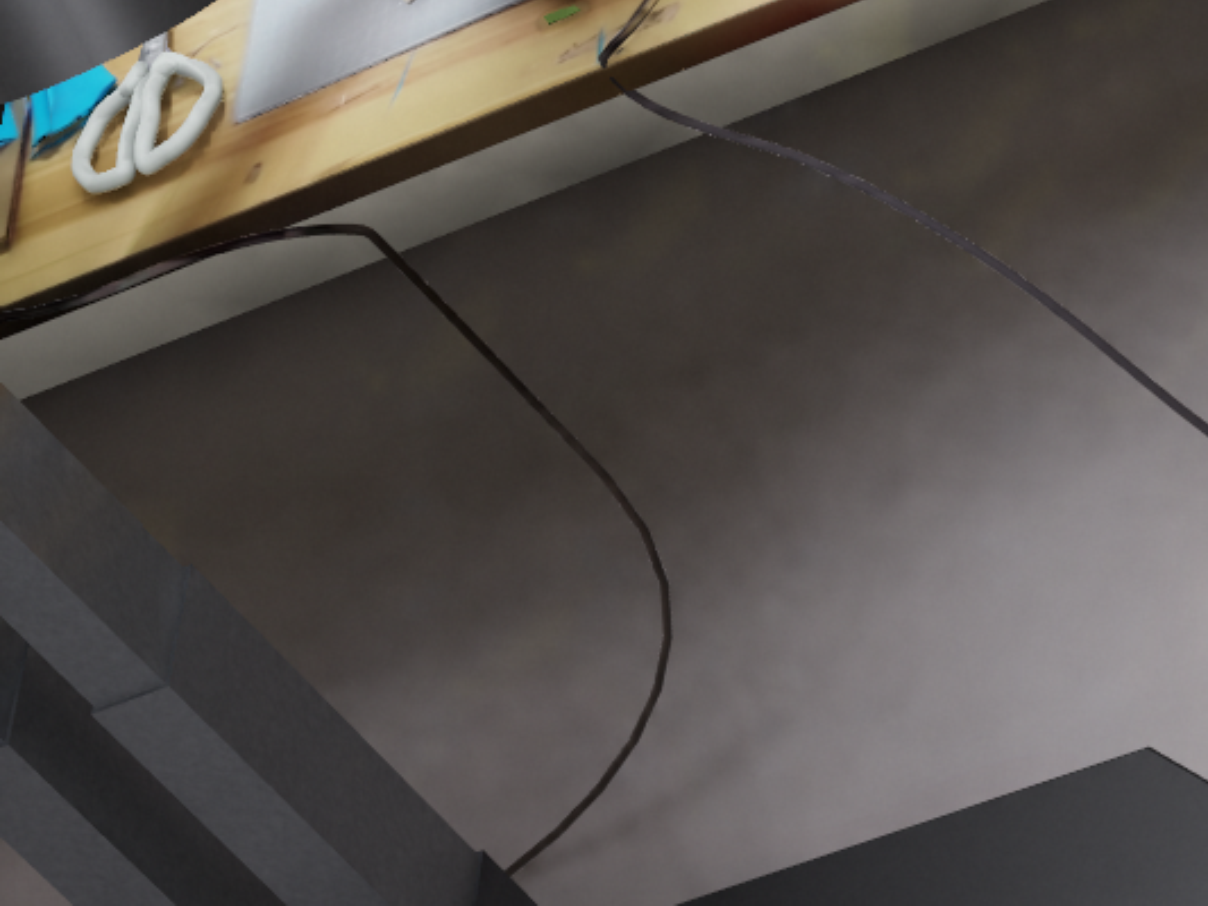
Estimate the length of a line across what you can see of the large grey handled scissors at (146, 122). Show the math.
Actual size ~ 9.5 cm
Opposite edges: (93, 194), (194, 59)
Size in the image = sqrt((194 - 93)**2 + (194 - 59)**2) = 169 px
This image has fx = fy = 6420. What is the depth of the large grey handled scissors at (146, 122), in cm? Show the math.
Depth = focal length * actual size / size in the image = 6420 * 9.5 / 169 = 360.9 cm
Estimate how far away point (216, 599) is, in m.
3.053
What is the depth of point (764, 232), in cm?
443.8
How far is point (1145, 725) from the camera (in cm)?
390.3
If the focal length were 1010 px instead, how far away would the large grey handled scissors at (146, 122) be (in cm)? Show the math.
Depth = focal length * actual size / size in the image = 1010 * 9.5 / 169 = 56.8 cm
